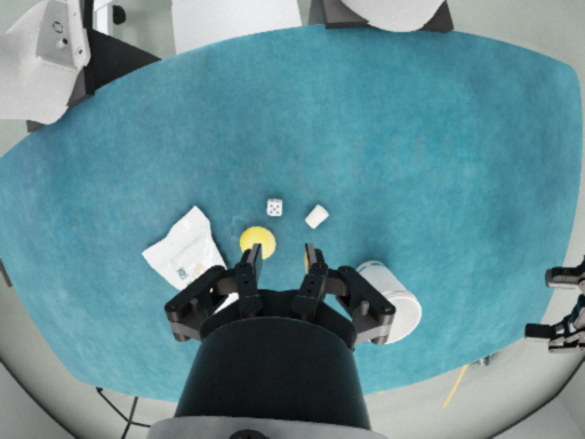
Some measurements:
[request] What is the distance between the camera and pixel (459,356)? Reply in plain English.
[reply] Seen from the camera, pixel (459,356) lies at a depth of 17 inches.
[request] How far does the snack bag at (178,250) lie from the point of view of this shot? Reply in plain English.
[reply] From the lens, the snack bag at (178,250) is about 13 inches away.
[request] Range to pixel (75,258)? Reply in plain English.
[reply] The distance from the camera to pixel (75,258) comes out to 14 inches.
[request] Pixel (445,224) — depth? Reply in plain English.
[reply] Pixel (445,224) is at a depth of 13 inches.
[request] Where along the depth axis is pixel (385,186), counting from the camera? Reply in plain English.
[reply] In this image, the depth of pixel (385,186) is roughly 12 inches.
[request] In this picture, how far from the camera is pixel (197,174)? Reply in plain English.
[reply] The distance from the camera to pixel (197,174) is 12 inches.
